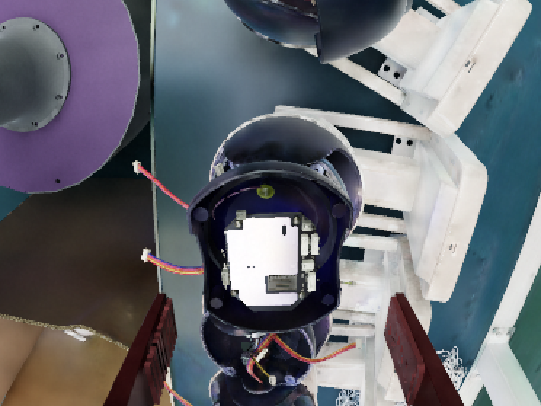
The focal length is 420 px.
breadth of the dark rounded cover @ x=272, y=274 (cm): 8.9
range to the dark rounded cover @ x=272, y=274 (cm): 24.1
